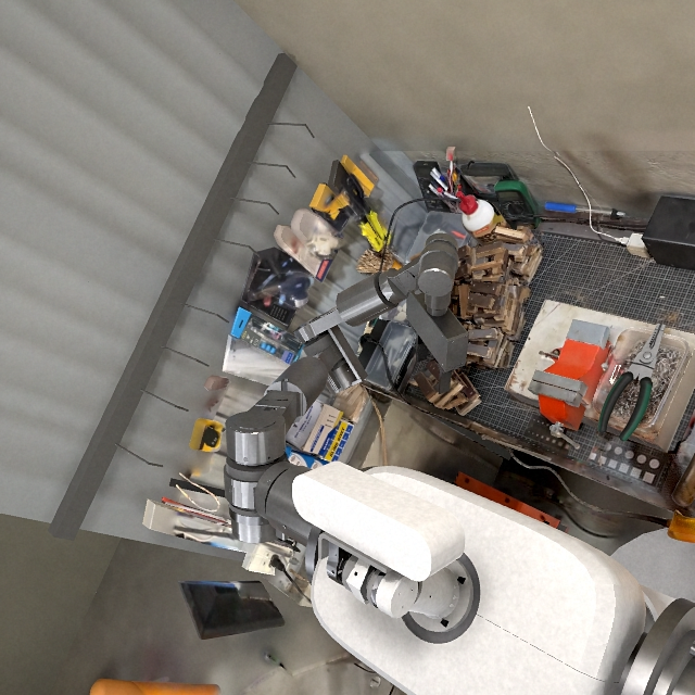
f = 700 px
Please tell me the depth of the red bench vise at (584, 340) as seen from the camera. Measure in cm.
120

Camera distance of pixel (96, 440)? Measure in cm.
128

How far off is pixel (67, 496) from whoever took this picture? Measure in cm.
127

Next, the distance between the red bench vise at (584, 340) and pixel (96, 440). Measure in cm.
90

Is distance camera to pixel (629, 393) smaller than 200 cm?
Yes

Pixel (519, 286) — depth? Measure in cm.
147

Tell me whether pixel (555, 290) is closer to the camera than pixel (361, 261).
Yes

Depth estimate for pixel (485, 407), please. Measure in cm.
144

